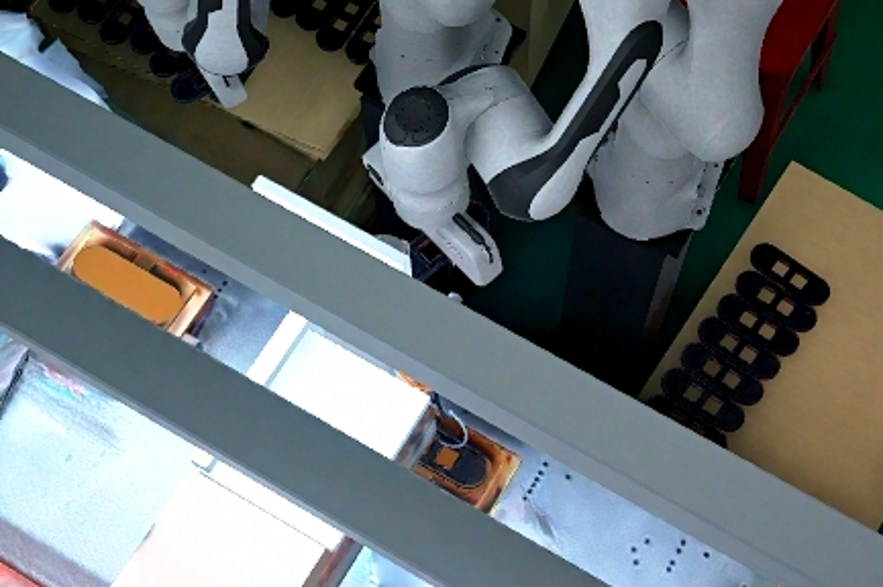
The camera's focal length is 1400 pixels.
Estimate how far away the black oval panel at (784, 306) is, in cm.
214.6
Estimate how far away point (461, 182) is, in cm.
153.7
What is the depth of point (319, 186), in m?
2.294
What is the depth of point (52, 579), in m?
1.661
